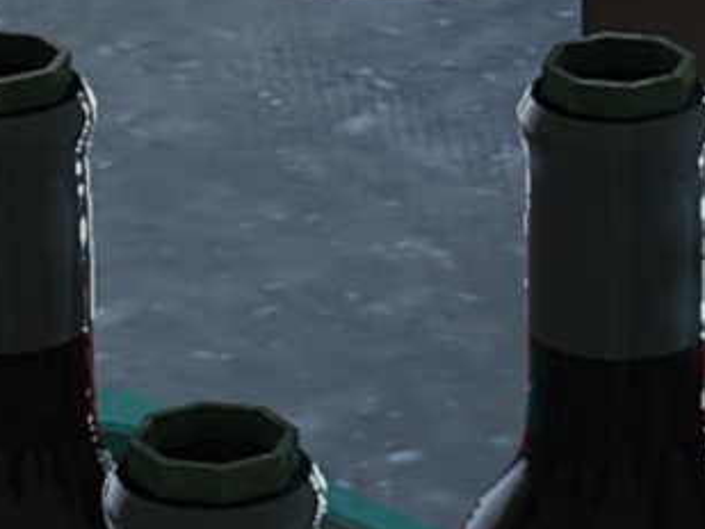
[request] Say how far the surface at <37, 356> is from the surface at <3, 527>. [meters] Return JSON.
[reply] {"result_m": 0.026}
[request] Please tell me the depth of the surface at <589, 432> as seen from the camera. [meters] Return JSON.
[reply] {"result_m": 1.127}
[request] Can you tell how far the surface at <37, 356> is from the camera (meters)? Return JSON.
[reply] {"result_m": 1.128}
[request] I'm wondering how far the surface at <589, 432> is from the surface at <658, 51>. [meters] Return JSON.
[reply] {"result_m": 0.055}
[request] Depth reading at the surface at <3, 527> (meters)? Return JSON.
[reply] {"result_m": 1.132}
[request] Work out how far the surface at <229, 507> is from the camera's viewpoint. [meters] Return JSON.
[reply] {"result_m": 1.016}
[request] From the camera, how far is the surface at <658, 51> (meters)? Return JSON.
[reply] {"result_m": 1.126}
